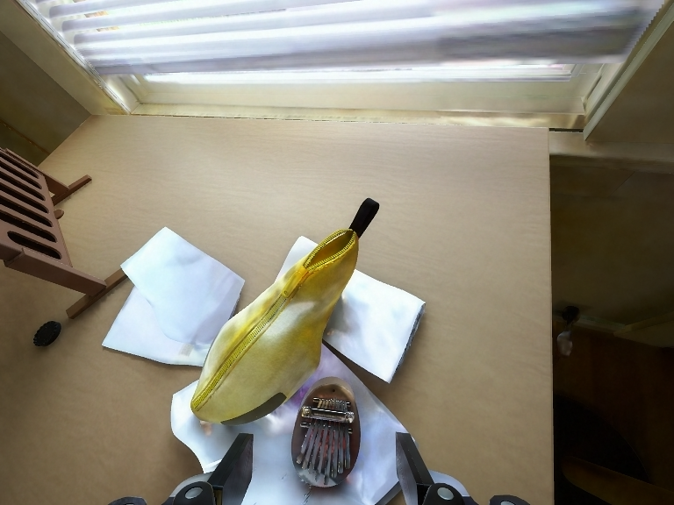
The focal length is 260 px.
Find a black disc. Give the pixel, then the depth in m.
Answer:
(43, 333), 0.330 m

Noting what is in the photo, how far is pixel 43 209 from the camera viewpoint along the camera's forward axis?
37.5 centimetres

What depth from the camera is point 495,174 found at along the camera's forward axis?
314 millimetres

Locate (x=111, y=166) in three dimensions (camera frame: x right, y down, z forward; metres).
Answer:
(-0.424, -0.162, 0.492)

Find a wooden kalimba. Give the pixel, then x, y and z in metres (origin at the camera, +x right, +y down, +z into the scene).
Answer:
(316, 438), at (-0.015, 0.138, 0.194)

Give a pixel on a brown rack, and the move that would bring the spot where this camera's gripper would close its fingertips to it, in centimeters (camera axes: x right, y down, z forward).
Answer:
(40, 231), offset (-36.9, -12.8, 19.3)

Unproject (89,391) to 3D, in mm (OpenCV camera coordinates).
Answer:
(-271, 152, 287)

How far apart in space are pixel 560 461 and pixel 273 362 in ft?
2.97

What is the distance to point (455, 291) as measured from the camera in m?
0.26

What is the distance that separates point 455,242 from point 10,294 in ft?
2.03

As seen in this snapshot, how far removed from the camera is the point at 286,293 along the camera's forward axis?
0.732ft

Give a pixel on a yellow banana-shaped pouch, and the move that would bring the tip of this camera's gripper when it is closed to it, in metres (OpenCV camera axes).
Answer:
(286, 352), offset (-0.035, -0.021, 0.073)

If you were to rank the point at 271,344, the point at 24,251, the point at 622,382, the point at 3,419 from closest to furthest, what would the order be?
the point at 271,344 < the point at 24,251 < the point at 3,419 < the point at 622,382

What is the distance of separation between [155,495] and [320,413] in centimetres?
17.6

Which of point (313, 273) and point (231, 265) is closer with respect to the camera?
point (313, 273)

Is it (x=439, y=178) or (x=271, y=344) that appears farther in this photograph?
(x=439, y=178)

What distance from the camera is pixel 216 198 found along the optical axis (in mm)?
392

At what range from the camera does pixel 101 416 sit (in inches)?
10.68

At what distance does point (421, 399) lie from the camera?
223 millimetres

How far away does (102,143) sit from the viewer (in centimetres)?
54.0

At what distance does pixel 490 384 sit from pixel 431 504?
167 mm

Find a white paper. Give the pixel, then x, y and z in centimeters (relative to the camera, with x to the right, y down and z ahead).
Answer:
[174,273], at (-19.7, 2.6, 31.7)
